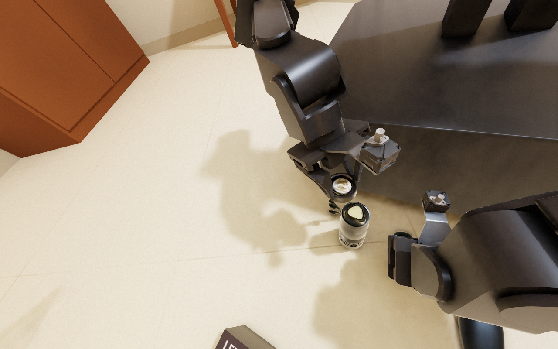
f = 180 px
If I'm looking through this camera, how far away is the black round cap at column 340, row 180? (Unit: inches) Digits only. 12.1
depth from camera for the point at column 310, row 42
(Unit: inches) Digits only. 8.1
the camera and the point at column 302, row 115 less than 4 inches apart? no
